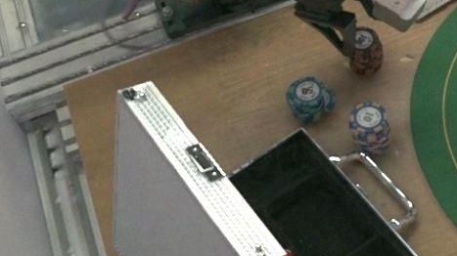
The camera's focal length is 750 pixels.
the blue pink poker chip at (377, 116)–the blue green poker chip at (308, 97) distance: 8.3 centimeters
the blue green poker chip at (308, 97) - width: 4.0 centimeters
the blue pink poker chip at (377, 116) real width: 3.9 centimeters
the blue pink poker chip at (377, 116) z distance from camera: 79.5 centimeters
